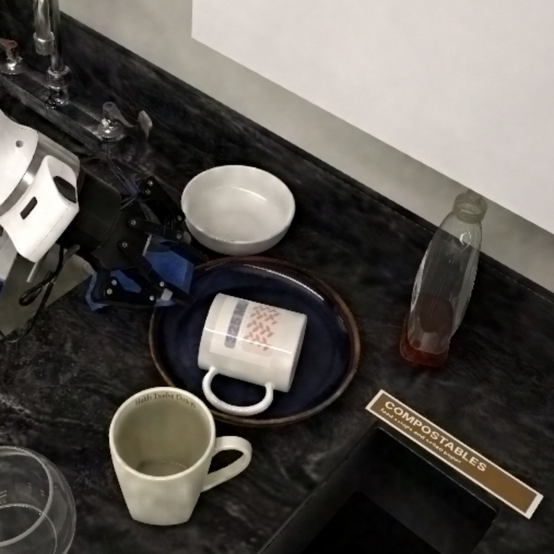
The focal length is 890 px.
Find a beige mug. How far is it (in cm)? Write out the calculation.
Position in the image: (166, 423)
Opposite edges: (122, 491), (210, 411)
Span in the image = √((210 - 122)² + (491 - 411)²) = 119 px
Actual span ≈ 10.4 cm
Distance from the camera = focal length · actual span / span in the image = 890 · 10.4 / 119 = 77.8 cm
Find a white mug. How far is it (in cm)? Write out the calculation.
Position in the image: (233, 334)
Opposite edges: (233, 414), (261, 303)
Span in the image = √((261 - 233)² + (414 - 303)²) = 114 px
Actual span ≈ 11.5 cm
Distance from the camera = focal length · actual span / span in the image = 890 · 11.5 / 114 = 89.8 cm
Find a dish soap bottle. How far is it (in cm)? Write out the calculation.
Position in the image: (439, 319)
Opposite edges: (415, 281), (470, 297)
Span in the image = √((470 - 415)² + (297 - 281)²) = 57 px
Actual span ≈ 5.9 cm
Distance from the camera = focal length · actual span / span in the image = 890 · 5.9 / 57 = 92.1 cm
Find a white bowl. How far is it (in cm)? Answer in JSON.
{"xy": [243, 215], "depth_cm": 111.9}
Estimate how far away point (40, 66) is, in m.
1.34
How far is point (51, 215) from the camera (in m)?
0.75
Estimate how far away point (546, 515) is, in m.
0.85
